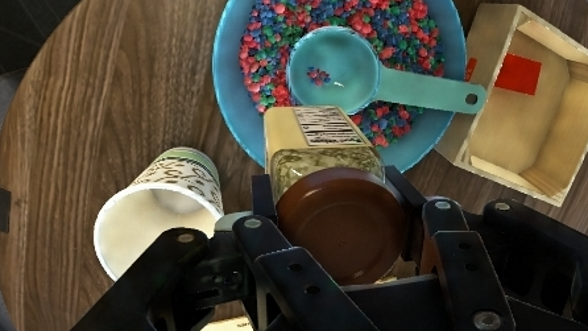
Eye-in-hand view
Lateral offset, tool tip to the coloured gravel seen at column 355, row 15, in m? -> Approximately 0.050 metres to the right.
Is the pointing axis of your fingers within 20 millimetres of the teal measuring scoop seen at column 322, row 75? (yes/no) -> no
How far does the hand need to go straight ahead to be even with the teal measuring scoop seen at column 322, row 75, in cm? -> Still 14.9 centimetres.
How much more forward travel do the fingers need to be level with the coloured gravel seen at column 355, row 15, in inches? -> About 5.7 inches along the axis.
